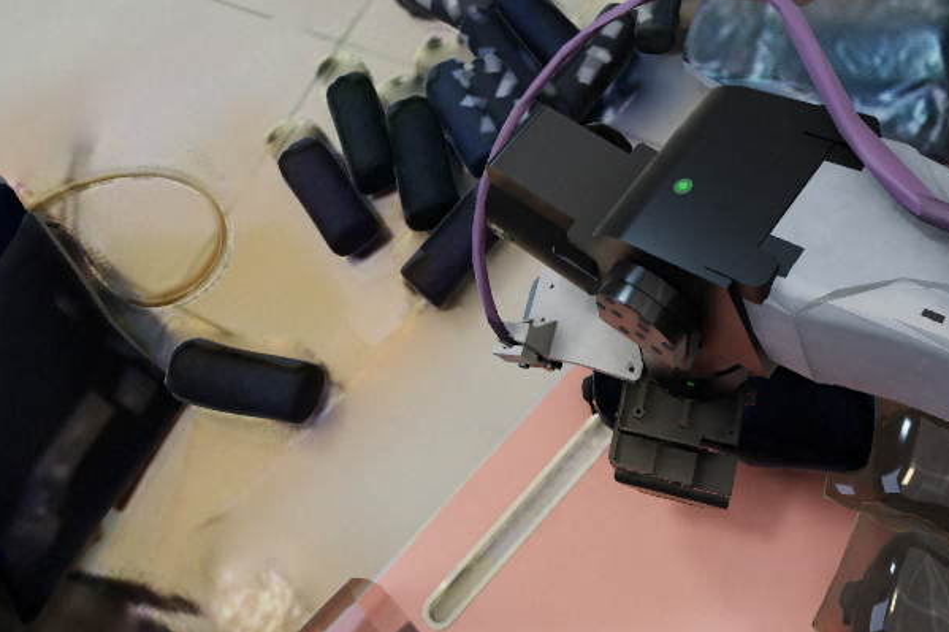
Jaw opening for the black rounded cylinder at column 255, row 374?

I'd estimate 6.7 centimetres.

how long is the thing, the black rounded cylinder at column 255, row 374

Around 16.6 centimetres, longest side.

